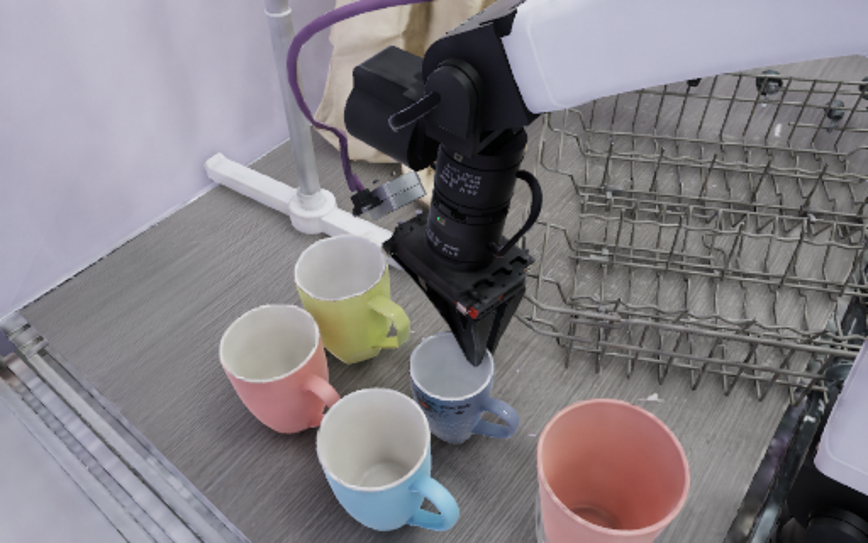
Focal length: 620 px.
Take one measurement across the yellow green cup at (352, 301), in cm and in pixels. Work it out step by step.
Real size ≈ 12.5 cm
Endpoints: (329, 237), (372, 357)
Size in pixels = √((372 − 329)² + (357 − 237)²) = 127 px
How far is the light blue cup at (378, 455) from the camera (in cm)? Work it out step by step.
Real size ≈ 10.9 cm
Endpoints: (356, 392), (403, 524)
Size in pixels = √((403 − 356)² + (524 − 392)²) = 140 px
Distance from the camera = focal length × real size ÷ size in pixels = 620 × 10.9 ÷ 140 = 48.3 cm
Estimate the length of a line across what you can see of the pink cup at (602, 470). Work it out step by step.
Real size ≈ 8.8 cm
Endpoints: (537, 470), (689, 470)
Size in pixels = 689 − 537 = 152 px
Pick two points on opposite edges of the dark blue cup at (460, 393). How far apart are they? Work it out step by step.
Real size ≈ 9.6 cm
Endpoints: (434, 334), (478, 434)
Size in pixels = √((478 − 434)² + (434 − 334)²) = 109 px
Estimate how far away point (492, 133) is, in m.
0.375
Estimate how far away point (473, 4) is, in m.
0.675
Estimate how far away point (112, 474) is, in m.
0.594
